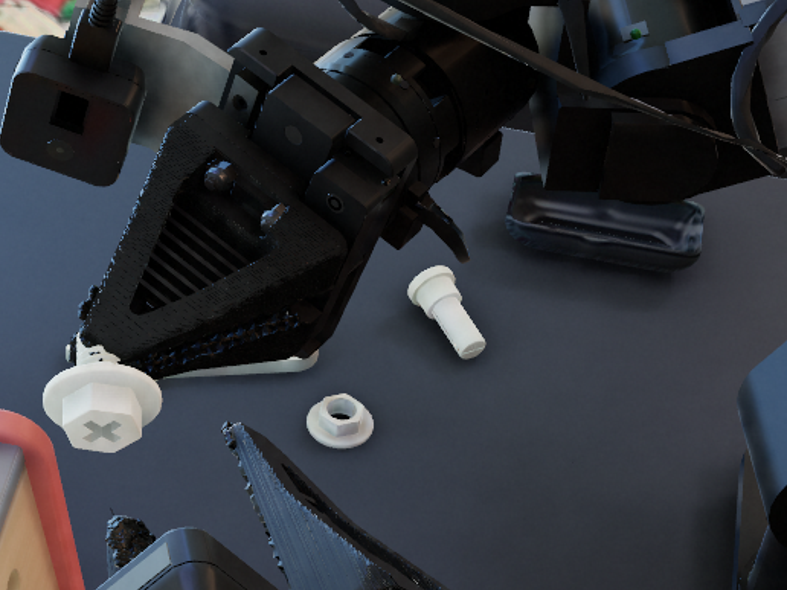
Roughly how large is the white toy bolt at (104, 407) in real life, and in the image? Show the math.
Real span ≈ 2.9 cm
Edges: (55, 376), (141, 430)
Span in the image = √((141 − 55)² + (430 − 376)²) = 102 px
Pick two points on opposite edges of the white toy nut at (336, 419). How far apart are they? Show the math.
Real span ≈ 3.0 cm
Edges: (319, 402), (361, 444)
Span in the image = √((361 − 319)² + (444 − 402)²) = 59 px
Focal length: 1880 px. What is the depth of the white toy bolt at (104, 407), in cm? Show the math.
Distance from the camera = focal length × real span / span in the image = 1880 × 2.9 / 102 = 53.5 cm
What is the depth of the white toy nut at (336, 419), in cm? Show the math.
Distance from the camera = focal length × real span / span in the image = 1880 × 3.0 / 59 = 95.6 cm
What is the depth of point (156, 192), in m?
0.564
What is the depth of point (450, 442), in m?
0.954
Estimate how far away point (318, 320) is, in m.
0.592
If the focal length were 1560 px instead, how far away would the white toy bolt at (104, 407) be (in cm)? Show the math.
Distance from the camera = focal length × real span / span in the image = 1560 × 2.9 / 102 = 44.4 cm
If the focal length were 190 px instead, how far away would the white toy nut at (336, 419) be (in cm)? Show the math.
Distance from the camera = focal length × real span / span in the image = 190 × 3.0 / 59 = 9.7 cm
